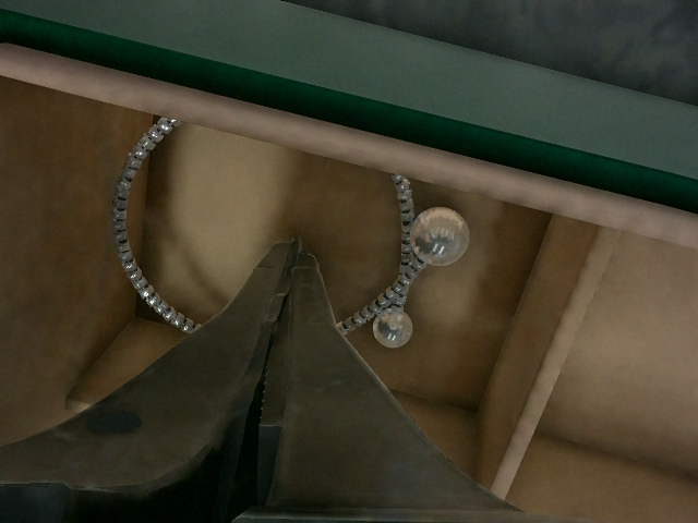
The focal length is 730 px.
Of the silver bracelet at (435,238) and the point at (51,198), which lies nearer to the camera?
the point at (51,198)
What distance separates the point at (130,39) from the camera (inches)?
3.3 in
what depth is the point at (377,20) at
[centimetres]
13.5 cm
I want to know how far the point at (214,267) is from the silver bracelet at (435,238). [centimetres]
4.9 cm
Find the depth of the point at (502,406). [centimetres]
13.7 cm
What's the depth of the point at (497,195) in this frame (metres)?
0.077 m
